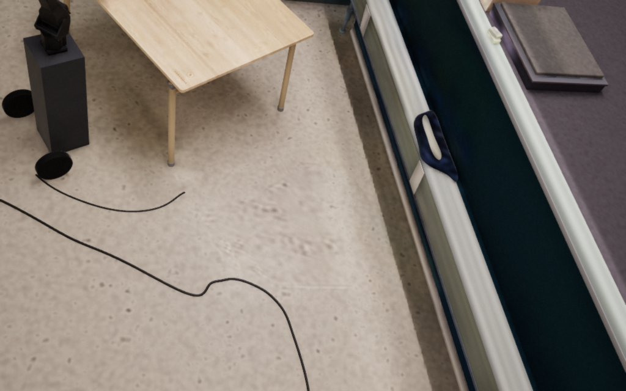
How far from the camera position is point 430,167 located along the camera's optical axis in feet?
7.17

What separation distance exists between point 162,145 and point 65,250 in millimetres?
570

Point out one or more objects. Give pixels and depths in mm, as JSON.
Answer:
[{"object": "flat rectangular slab", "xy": [533, 38], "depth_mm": 1943}]

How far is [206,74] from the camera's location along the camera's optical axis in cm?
213.0

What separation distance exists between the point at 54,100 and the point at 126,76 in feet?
1.83

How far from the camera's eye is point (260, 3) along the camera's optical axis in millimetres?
2408

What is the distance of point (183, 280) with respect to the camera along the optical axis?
2.18m

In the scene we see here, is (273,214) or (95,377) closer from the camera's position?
(95,377)

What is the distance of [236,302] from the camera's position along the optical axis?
218.4 centimetres

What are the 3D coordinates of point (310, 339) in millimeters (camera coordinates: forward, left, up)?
(2173, 9, -490)

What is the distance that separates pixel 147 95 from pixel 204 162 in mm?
397

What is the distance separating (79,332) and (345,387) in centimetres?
86.7

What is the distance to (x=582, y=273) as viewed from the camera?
1546 millimetres

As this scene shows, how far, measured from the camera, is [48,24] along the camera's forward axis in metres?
1.99

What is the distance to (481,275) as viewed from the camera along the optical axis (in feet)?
6.48

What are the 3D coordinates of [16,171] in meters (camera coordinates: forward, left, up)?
(2.262, 1.049, 0.086)

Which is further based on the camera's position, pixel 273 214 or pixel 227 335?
pixel 273 214

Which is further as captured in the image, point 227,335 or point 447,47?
point 447,47
